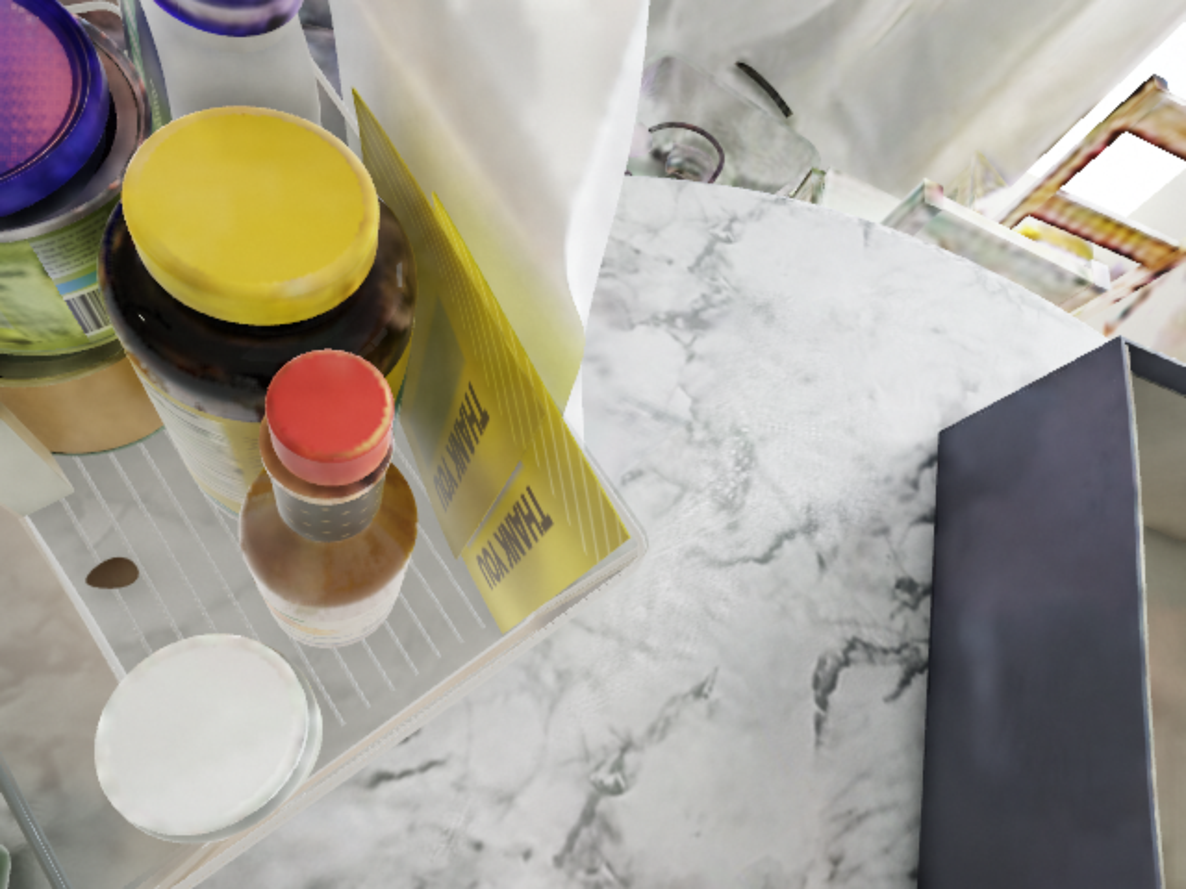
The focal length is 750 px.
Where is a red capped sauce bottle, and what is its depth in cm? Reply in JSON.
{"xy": [306, 538], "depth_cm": 18.5}
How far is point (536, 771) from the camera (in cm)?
30.1
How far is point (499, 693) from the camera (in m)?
0.307
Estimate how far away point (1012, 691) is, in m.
0.317
